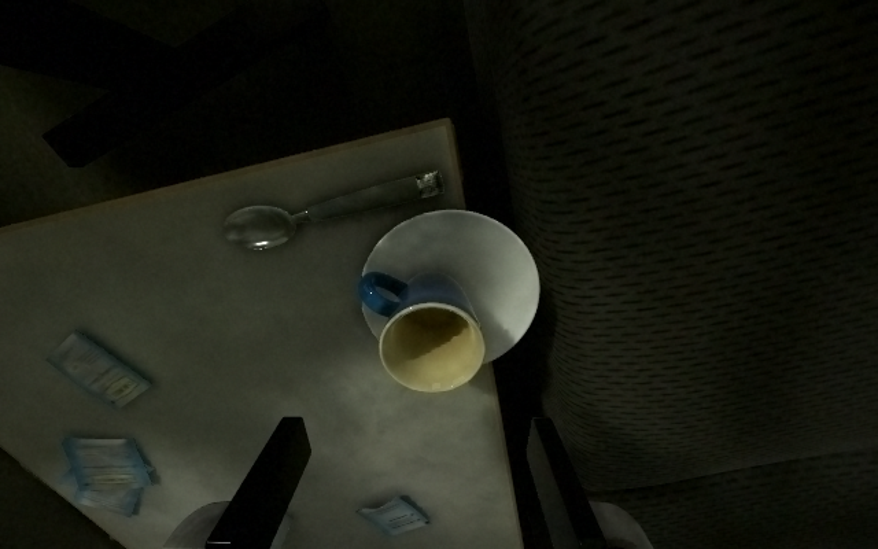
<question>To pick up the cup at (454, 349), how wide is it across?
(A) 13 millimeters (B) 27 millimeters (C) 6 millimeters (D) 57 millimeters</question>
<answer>D</answer>
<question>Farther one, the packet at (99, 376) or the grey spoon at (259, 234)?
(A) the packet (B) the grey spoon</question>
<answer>A</answer>
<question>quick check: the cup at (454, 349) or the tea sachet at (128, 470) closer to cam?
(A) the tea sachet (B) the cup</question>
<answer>B</answer>
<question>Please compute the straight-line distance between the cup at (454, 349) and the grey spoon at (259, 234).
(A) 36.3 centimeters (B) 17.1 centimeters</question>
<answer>B</answer>
